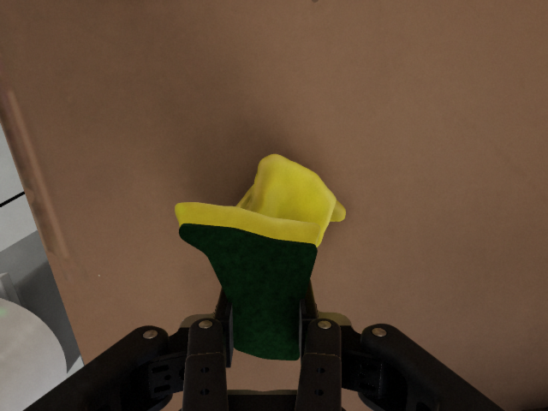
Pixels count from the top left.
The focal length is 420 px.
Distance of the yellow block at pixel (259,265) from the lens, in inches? 7 inches
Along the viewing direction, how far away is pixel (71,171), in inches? 10 inches
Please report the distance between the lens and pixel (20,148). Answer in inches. 10 inches
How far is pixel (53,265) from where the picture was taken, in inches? 11 inches
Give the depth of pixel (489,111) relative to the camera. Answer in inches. 10 inches
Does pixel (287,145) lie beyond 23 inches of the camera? No
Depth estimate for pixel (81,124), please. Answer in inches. 10 inches
